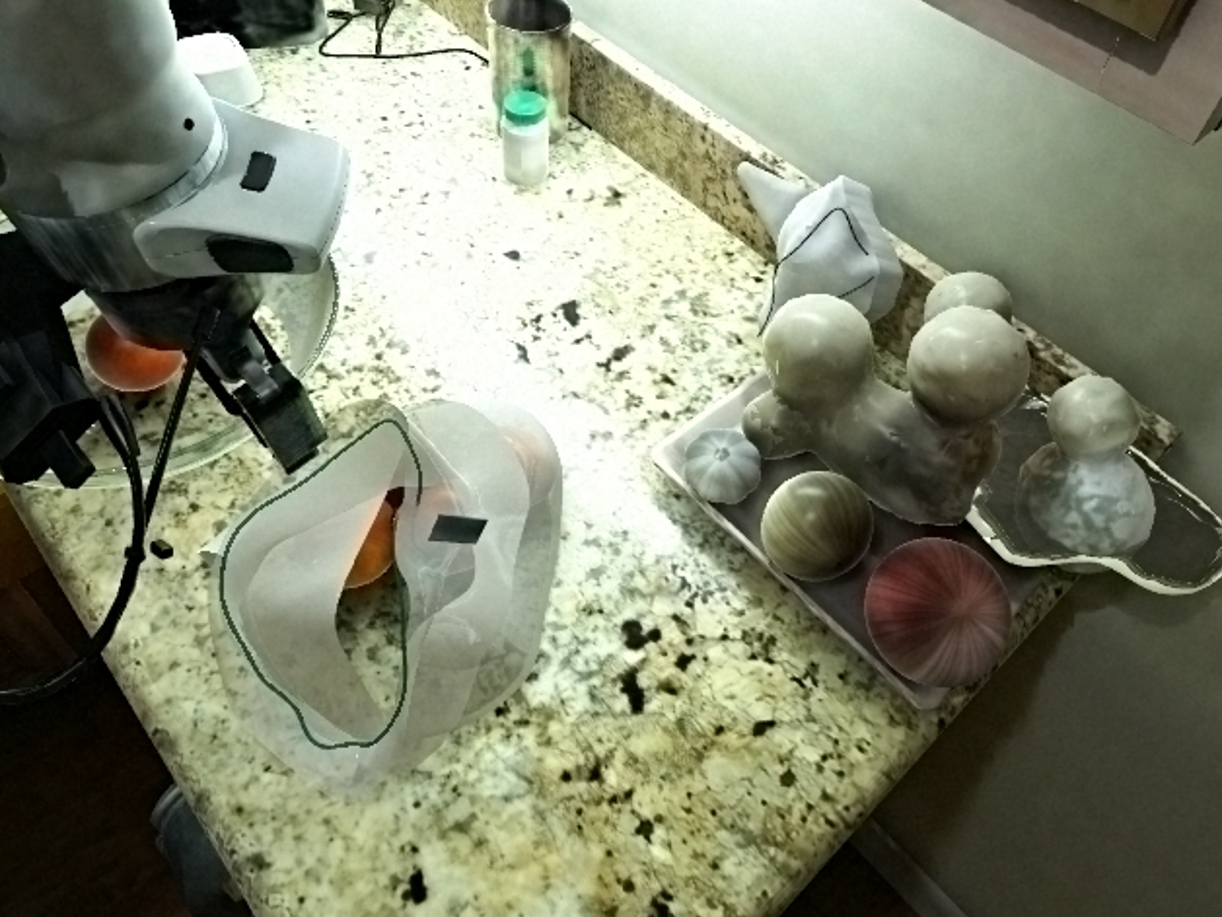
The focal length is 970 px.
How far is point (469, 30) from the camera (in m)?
1.178
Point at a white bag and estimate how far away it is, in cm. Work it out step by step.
Location: (493, 511)
Endpoints: (247, 730), (546, 430)
Size in the image = √((546 − 247)² + (730 − 430)²) = 424 px
Physical size ≈ 27.2 cm
Depth = focal length × physical size / size in the image = 970 × 27.2 / 424 = 62.2 cm
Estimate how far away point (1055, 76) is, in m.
0.677
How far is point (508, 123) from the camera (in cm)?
95.6
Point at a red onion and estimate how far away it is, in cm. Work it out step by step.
Location: (927, 590)
Endpoints: (937, 537), (937, 687)
Size in the image = 687 − 537 = 150 px
Physical size ≈ 9.6 cm
Depth = focal length × physical size / size in the image = 970 × 9.6 / 150 = 62.1 cm
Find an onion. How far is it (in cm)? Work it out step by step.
Location: (833, 511)
Endpoints: (760, 525), (873, 525)
Size in the image = 873 − 760 = 113 px
Physical size ≈ 7.9 cm
Depth = focal length × physical size / size in the image = 970 × 7.9 / 113 = 67.8 cm
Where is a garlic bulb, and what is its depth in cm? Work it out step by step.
Location: (736, 464)
Endpoints: (694, 438), (749, 492)
Size in the image = √((749 − 694)² + (492 − 438)²) = 77 px
Physical size ≈ 5.8 cm
Depth = focal length × physical size / size in the image = 970 × 5.8 / 77 = 73.1 cm
